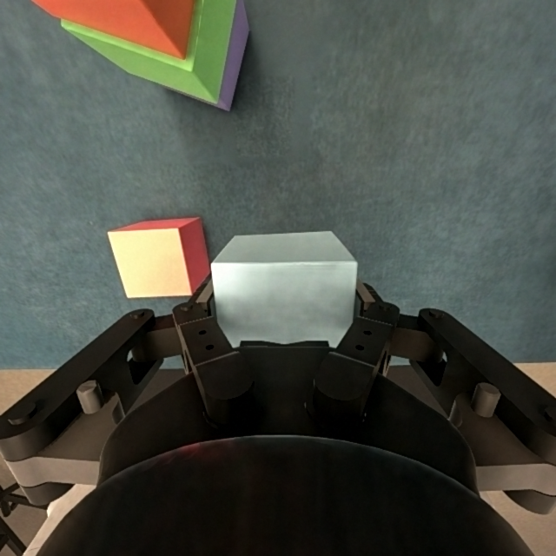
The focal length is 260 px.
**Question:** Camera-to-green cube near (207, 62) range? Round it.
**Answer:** 16 cm

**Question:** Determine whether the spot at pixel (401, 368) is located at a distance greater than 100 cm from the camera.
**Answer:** no

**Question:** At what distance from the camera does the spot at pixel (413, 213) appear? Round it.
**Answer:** 30 cm

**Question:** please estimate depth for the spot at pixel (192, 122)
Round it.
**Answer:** 27 cm

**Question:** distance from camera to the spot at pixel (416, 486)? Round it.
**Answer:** 3 cm

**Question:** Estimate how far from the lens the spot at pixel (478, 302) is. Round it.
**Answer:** 35 cm

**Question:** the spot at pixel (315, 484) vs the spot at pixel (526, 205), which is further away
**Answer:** the spot at pixel (526, 205)

